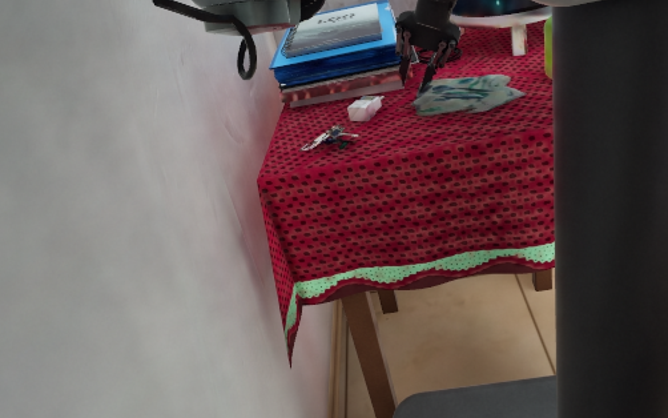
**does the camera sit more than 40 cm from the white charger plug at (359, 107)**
Yes

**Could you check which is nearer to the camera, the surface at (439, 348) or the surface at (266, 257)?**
The surface at (266, 257)

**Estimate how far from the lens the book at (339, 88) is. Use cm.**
88.1 cm

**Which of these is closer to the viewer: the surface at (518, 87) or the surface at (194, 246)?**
The surface at (194, 246)

